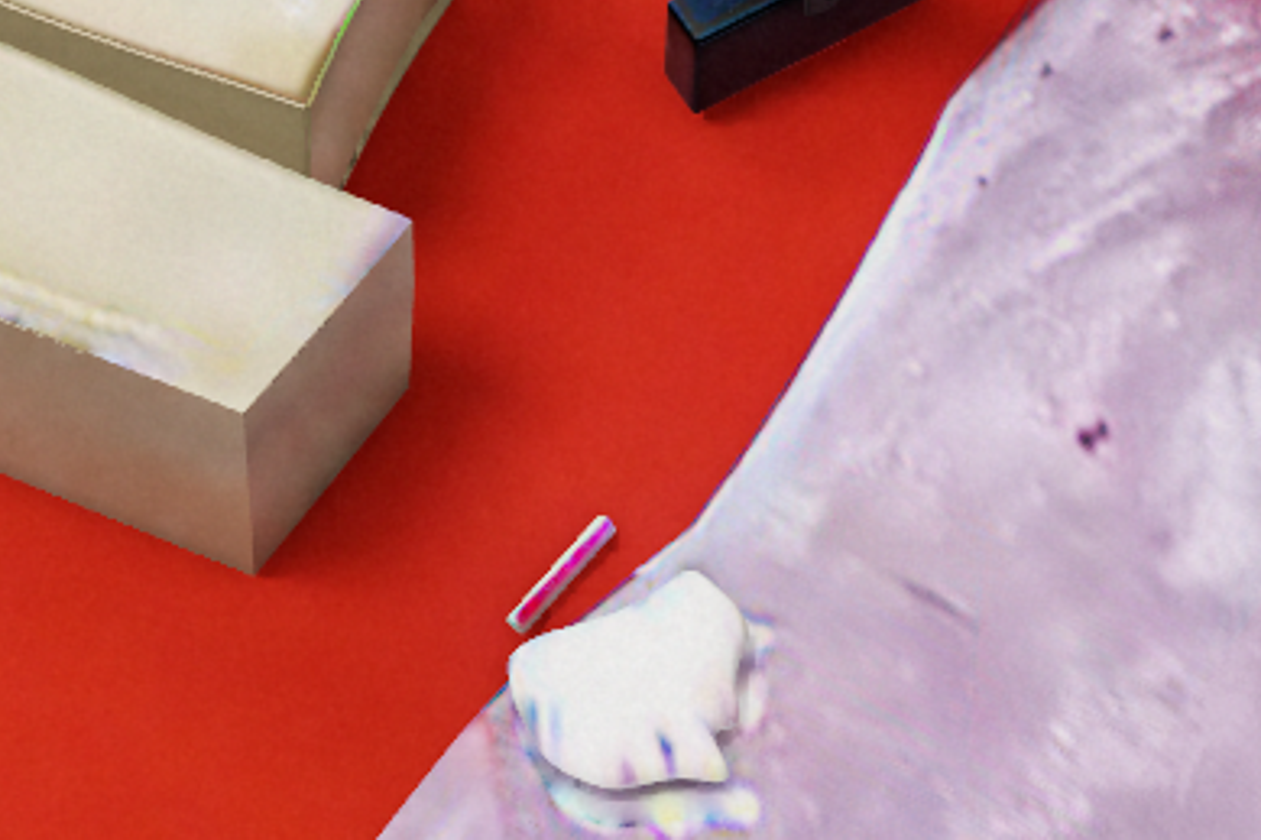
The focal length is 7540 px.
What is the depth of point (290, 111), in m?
3.86
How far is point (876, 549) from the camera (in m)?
3.91
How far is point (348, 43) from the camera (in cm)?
391.2
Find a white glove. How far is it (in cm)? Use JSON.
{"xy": [633, 692], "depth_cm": 384.3}
